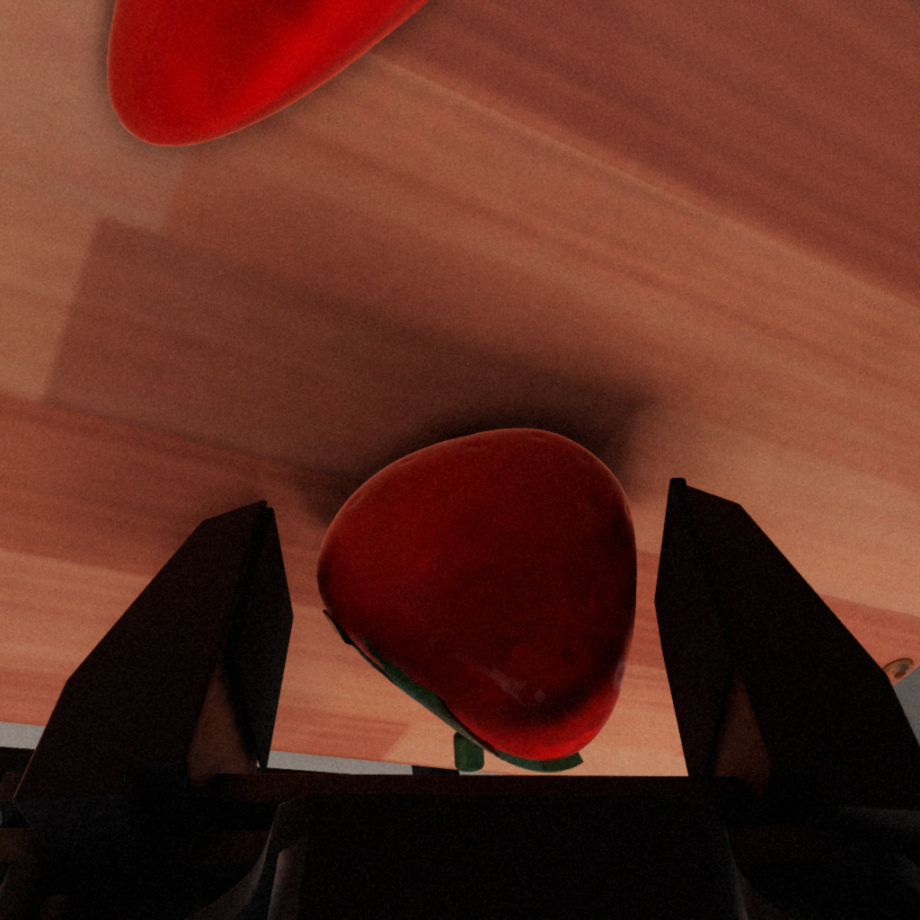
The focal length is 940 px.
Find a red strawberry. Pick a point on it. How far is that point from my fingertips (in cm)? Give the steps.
Where the fingertips would meet: pixel (475, 551), depth ≈ 13.2 cm
Red strawberry: pixel (494, 595), depth ≈ 10.8 cm
Ahead = object depth - fingertip depth = 10.8 - 13.2 = -2.4 cm
Right of the fingertips ≈ 0.2 cm
Down from the fingertips ≈ 0.3 cm
Total distance = sqrt(ahead^2 + right^2 + down^2) = sqrt((-2.4)^2 + 0.2^2 + 0.3^2) = 2.4 cm
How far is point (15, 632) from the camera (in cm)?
15.0
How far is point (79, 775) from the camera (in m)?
0.085
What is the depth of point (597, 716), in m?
0.116
